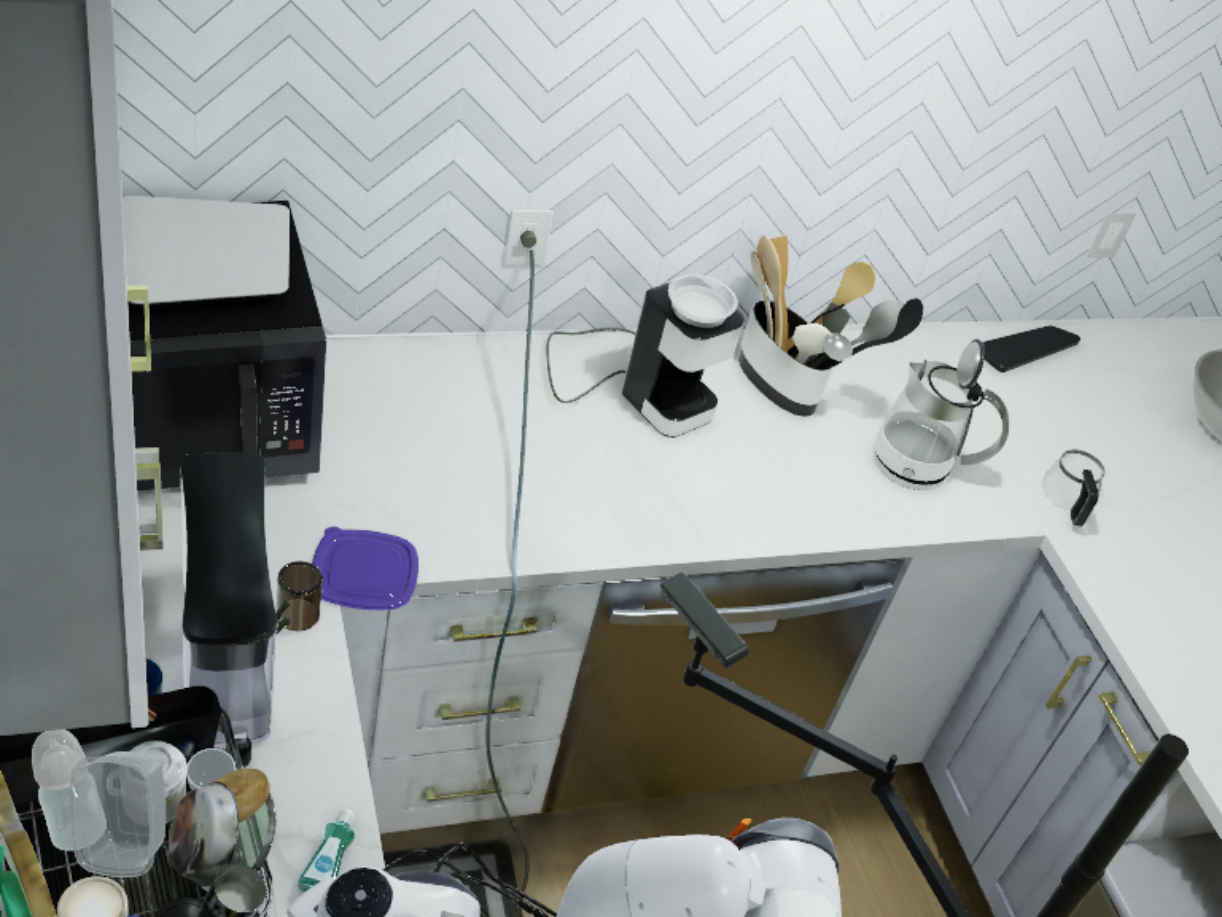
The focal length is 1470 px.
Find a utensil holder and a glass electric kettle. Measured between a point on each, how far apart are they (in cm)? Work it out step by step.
Utensil holder: at (767, 344), depth ~ 290.1 cm
Glass electric kettle: at (915, 437), depth ~ 277.0 cm
Gap in the image plane ~ 32.2 cm
Depth gap = 290.1 - 277.0 = 13.1 cm
Distance = sqrt(gap in the image plane**2 + depth gap**2) = sqrt(32.2**2 + 13.1**2) = 34.8 cm
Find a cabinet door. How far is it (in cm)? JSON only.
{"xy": [105, 88], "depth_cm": 114.8}
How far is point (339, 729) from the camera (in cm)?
221.2
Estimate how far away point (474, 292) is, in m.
2.86
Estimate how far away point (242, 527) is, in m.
2.12
